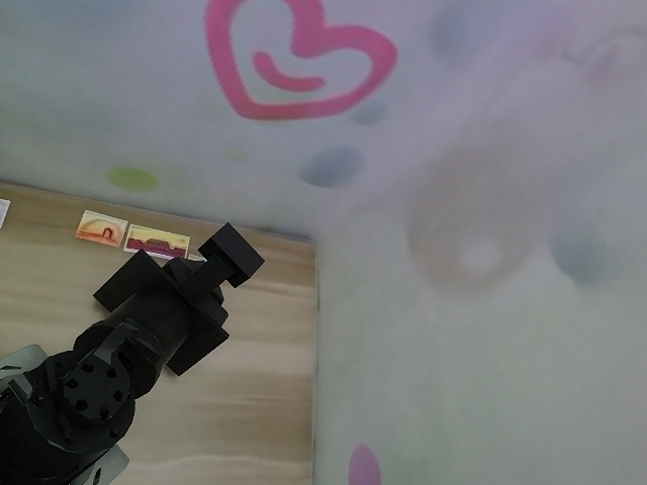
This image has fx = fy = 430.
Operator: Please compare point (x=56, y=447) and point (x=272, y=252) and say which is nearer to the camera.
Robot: Point (x=56, y=447)
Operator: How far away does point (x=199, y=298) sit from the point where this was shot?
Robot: ~335 millimeters
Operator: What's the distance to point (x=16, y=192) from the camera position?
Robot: ~411 millimeters
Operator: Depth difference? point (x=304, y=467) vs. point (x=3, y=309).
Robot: ~62 millimeters
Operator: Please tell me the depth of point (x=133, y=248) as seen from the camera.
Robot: ~438 millimeters
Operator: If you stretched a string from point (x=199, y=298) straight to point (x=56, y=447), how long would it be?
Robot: ~137 millimeters
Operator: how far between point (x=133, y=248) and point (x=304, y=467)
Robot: ~281 millimeters
